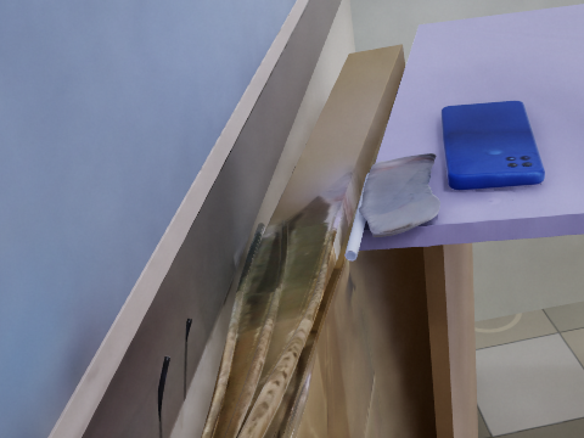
Operator: Depth to point (x=327, y=376), please.
(a) 20.2 inches
(b) 29.3 inches
(c) 42.5 inches
Robot: (a) 20.2 inches
Operator: I want to know how far point (x=128, y=273) is from the camera.
(a) 15.3 inches
(b) 26.2 inches
(c) 8.9 inches
(d) 45.0 inches
Robot: (a) 15.3 inches
Operator: Could you estimate how far the white tube seen at (x=357, y=241) is from the camera?
(a) 22.2 inches
(b) 4.8 inches
(c) 10.3 inches
Robot: (a) 22.2 inches
Operator: In terms of distance to the camera, which is greater: point (x=331, y=413) or the blue phone seen at (x=489, y=158)?
(a) point (x=331, y=413)
(b) the blue phone seen at (x=489, y=158)
Robot: (b) the blue phone seen at (x=489, y=158)
